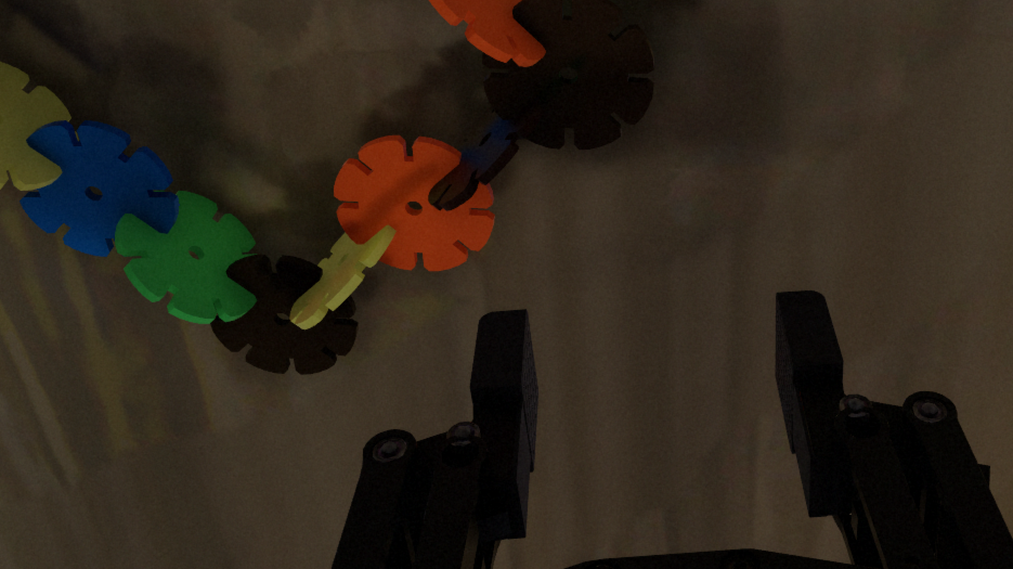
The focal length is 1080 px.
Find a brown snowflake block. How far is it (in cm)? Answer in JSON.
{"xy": [600, 90], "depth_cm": 20.2}
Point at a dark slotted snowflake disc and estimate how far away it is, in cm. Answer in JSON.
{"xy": [483, 143], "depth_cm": 21.1}
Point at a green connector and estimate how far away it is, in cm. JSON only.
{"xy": [163, 253], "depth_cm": 22.0}
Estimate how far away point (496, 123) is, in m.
0.21
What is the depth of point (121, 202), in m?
0.22
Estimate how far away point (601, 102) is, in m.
0.20
